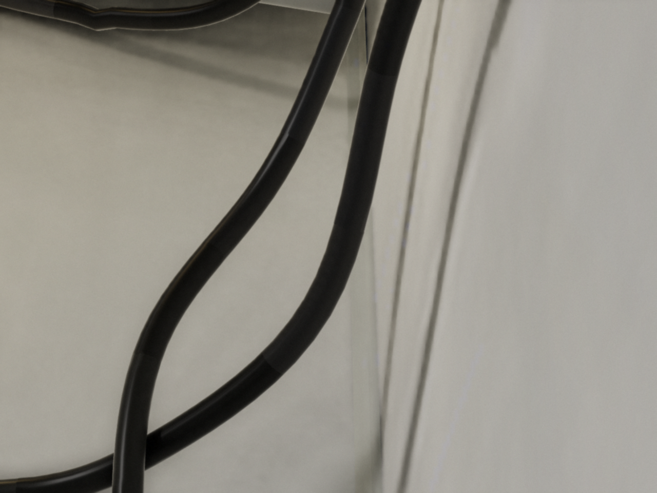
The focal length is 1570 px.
<question>What's the distance from my viewpoint to the point at (392, 11)?
A) 33.1 cm
B) 19.6 cm</question>
<answer>A)</answer>
<question>distance from camera to the power cord seen at (325, 61)?
A) 21.2 cm
B) 39.5 cm</question>
<answer>B)</answer>
<question>Quick one: how much further out is the black power cable seen at (384, 74) than the point at (585, 206)?
A) 9.0 cm
B) 14.2 cm</question>
<answer>A)</answer>
<question>Give me the depth of the point at (169, 245).
A) 46.0 cm
B) 31.8 cm
C) 22.0 cm</question>
<answer>A)</answer>
<question>Depth comparison between the point at (234, 428) and the point at (275, 355): which is farther?
A) the point at (275, 355)
B) the point at (234, 428)</question>
<answer>B)</answer>
<question>50 cm — is the point at (565, 232) closer than that to the camera?
A) Yes
B) No</question>
<answer>A)</answer>
<question>Could you tell me how far apart the power cord seen at (325, 61) and the black power cable seen at (384, 74) really are?
A) 8.7 cm
B) 18.3 cm
C) 12.6 cm
D) 6.0 cm</question>
<answer>D)</answer>
